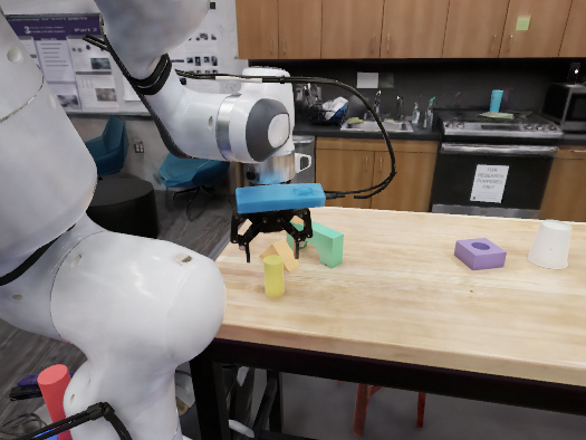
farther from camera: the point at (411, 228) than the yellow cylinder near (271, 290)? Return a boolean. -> true
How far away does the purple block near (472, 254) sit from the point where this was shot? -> 0.856 m or so.
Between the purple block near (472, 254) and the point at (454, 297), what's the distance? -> roughly 0.137 m
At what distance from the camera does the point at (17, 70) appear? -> It's 0.226 m away.
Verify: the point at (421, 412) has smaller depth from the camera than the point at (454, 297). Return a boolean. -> false
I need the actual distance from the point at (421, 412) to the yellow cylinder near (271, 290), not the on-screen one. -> ~1.186 m
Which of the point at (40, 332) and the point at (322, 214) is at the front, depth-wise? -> Looks like the point at (40, 332).
